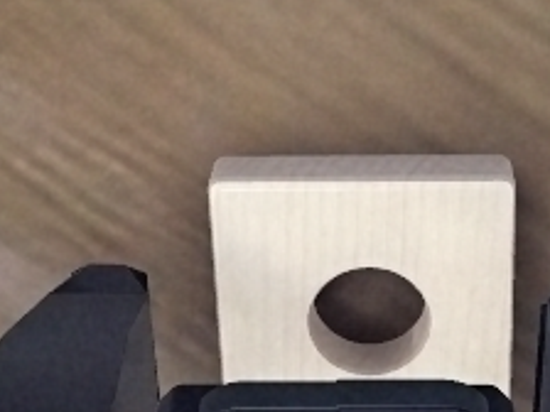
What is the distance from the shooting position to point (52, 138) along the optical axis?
0.678 feet

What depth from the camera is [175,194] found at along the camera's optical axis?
0.686 ft

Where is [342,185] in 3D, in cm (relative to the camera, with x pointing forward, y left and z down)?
(19.7, -0.9, -0.3)

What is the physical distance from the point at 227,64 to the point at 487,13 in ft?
0.121

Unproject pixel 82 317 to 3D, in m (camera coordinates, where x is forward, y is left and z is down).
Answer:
(0.164, 0.022, 0.013)

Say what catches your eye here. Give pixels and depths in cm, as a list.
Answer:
- square tile [472, 197]: 19.6 cm

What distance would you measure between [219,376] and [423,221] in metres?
0.045

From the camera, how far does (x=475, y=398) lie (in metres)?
0.106

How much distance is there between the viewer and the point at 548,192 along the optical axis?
0.673 ft

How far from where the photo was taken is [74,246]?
8.41 inches

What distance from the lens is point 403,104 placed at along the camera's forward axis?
0.659ft

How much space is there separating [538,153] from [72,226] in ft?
0.227

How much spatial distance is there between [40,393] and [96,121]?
0.211 ft

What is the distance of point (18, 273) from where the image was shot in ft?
0.709

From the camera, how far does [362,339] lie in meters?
0.217
